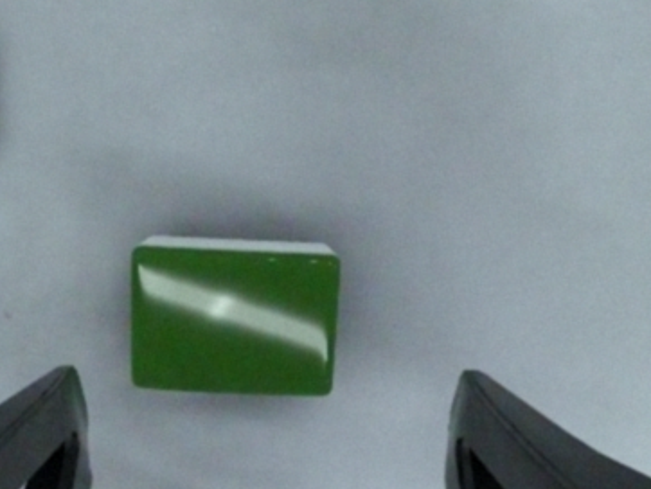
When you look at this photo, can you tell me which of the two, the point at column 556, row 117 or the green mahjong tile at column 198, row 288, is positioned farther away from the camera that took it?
That's the point at column 556, row 117.
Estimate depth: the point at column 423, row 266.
Roughly 17.1 cm from the viewpoint.
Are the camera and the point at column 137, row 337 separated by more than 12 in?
no
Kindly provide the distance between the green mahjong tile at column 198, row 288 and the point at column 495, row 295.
Straight line: 9.3 cm.
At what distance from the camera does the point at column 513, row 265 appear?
The depth is 17.5 cm.
